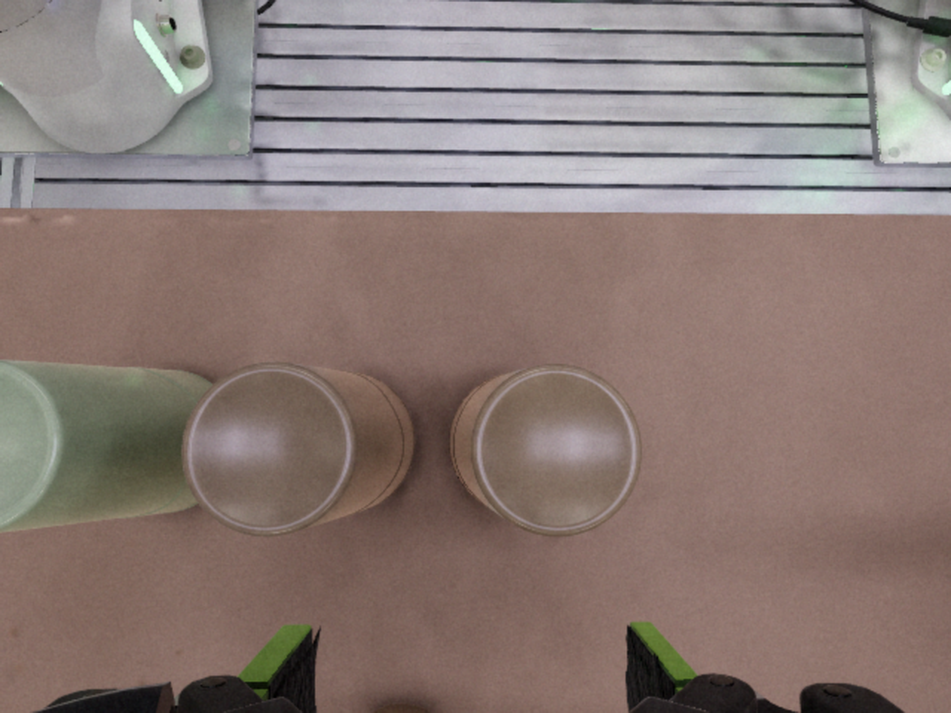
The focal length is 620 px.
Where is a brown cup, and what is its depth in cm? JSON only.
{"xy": [571, 480], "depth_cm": 24.0}
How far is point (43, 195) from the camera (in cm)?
55.2
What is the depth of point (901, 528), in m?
0.400
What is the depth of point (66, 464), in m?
0.241
